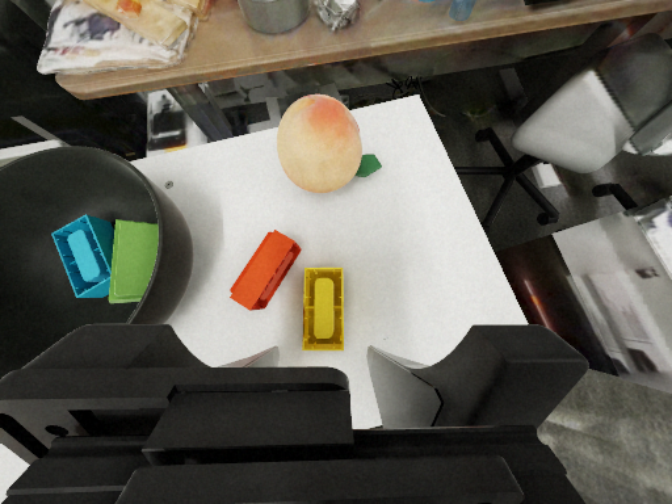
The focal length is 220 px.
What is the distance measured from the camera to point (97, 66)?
344 mm

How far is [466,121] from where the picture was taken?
1.047 metres

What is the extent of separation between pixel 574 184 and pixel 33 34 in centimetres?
196.9

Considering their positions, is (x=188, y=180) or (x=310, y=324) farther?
(x=188, y=180)

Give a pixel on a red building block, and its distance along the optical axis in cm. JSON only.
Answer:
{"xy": [274, 252], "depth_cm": 17.2}

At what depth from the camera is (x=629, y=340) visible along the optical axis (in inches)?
13.92

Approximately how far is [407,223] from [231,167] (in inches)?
7.44

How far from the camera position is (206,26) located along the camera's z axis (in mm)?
369

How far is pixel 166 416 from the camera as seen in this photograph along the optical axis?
0.033m

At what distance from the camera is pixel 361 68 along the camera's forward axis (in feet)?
3.369

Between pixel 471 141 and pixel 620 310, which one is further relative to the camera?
pixel 471 141

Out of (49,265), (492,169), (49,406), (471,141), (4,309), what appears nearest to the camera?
(49,406)

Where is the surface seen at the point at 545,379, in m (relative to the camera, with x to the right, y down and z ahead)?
(0.045, 0.028, 0.047)

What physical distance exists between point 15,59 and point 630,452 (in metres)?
2.256

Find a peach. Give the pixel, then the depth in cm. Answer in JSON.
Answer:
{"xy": [316, 126], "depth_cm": 14.7}

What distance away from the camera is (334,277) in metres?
0.192

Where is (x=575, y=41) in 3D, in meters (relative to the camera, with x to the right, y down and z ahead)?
(1.166, -1.026, 1.051)

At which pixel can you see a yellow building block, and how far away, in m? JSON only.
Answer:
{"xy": [327, 311], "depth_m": 0.169}

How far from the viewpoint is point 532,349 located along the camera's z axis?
4.6 cm

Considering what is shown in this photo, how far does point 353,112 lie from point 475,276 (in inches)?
8.20
